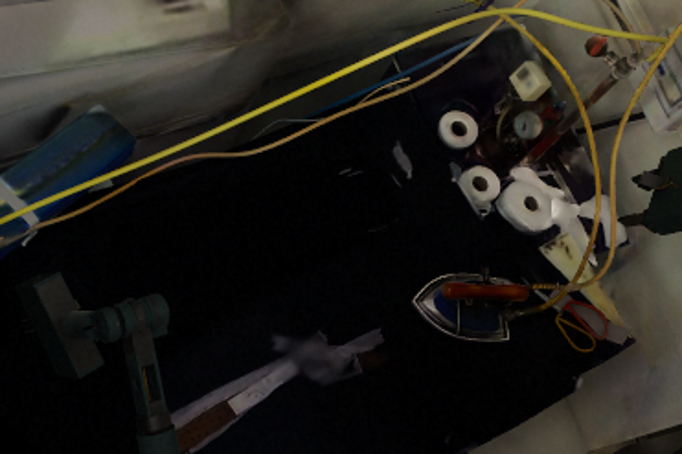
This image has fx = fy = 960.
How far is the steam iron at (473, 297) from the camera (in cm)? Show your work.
True size ~ 17.5 cm
Endpoints: (452, 274), (509, 337)
Size in the image = sqrt((509 - 452)**2 + (337 - 274)**2) = 85 px
Depth = focal length * true size / size in the image = 960 * 17.5 / 85 = 197.6 cm
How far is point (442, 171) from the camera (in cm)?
207.9
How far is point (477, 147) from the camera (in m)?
2.17
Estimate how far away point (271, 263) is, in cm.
185.1
